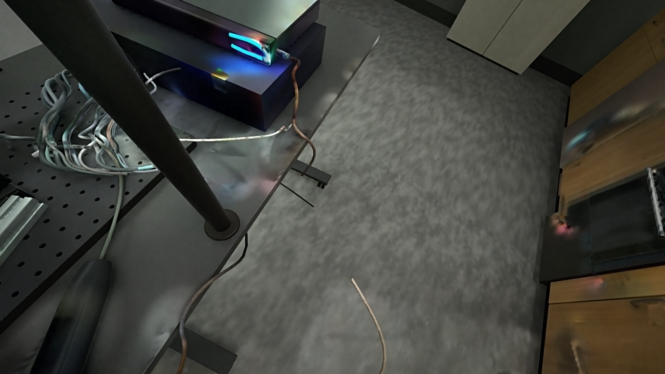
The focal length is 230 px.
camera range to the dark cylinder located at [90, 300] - 26.1 centimeters
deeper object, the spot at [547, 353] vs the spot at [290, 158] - the spot at [547, 353]
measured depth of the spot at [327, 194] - 141.7 centimeters
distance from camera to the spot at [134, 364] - 26.4 centimeters
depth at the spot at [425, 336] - 109.9 centimeters
